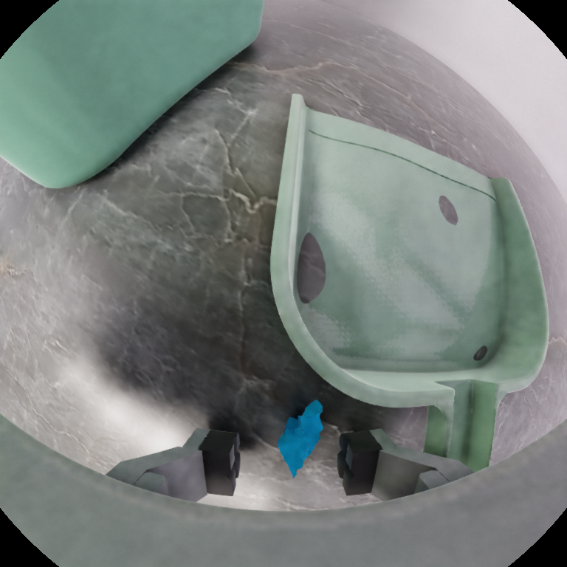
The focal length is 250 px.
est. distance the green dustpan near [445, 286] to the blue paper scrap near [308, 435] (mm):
86
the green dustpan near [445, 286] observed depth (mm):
97
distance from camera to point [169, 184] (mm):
92
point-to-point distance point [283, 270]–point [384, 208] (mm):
63
